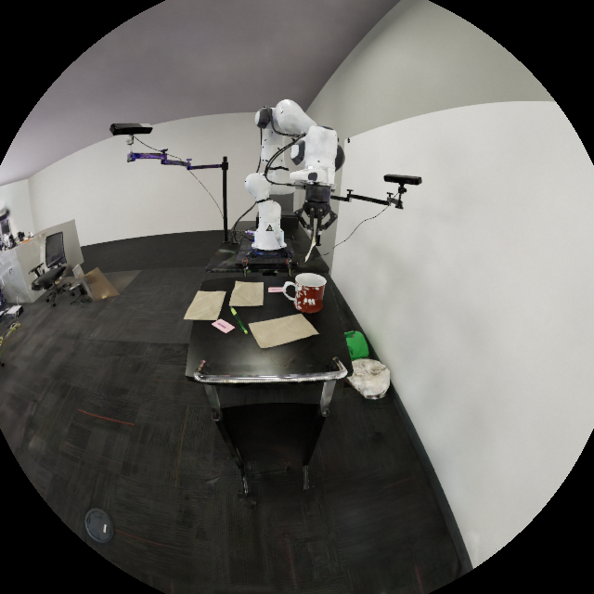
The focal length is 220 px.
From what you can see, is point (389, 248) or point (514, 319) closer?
point (514, 319)

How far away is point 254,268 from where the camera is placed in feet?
3.36

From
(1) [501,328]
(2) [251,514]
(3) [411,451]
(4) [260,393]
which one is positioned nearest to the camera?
(1) [501,328]

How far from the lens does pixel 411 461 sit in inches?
39.78

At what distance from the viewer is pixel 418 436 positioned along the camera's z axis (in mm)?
1071

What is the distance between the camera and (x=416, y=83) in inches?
31.45

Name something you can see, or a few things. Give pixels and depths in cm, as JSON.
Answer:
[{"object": "brown paper", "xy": [282, 327], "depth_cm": 60.6}, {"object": "maroon mug", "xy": [307, 303], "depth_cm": 66.3}]

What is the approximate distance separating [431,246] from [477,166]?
521 mm

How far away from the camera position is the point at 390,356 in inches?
59.83

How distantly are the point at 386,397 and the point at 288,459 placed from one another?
2.829 feet

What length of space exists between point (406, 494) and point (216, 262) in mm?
1695

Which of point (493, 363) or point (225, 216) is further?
point (225, 216)

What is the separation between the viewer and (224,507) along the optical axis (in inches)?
30.11

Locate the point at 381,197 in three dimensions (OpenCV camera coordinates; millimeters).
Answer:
(661, -777, 1537)

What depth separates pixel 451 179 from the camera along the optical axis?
0.82 metres

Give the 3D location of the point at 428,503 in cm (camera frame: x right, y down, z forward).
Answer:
(76.3, 120.0, 73.4)

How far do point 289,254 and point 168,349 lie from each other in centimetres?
149.1

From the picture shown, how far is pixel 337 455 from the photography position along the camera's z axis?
1103 millimetres
